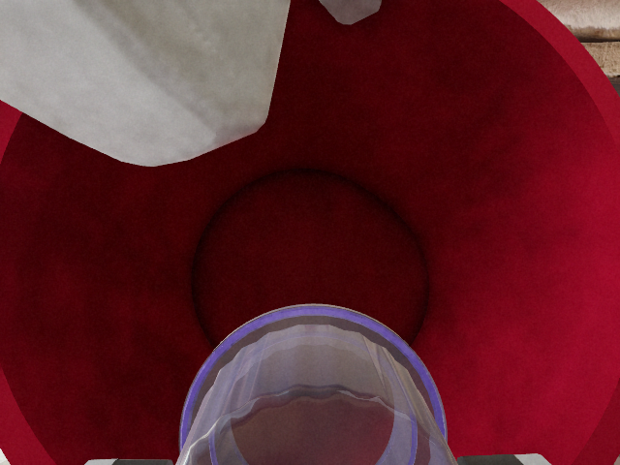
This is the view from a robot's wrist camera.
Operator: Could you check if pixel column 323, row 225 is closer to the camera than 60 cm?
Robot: yep
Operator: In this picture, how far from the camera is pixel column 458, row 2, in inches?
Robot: 6.1 in
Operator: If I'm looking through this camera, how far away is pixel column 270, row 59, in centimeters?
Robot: 8.8 cm
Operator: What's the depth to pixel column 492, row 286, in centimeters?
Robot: 21.0 cm
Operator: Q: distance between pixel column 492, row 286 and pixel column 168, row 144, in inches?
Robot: 6.9 in
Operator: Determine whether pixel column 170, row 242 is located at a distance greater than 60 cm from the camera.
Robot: nope
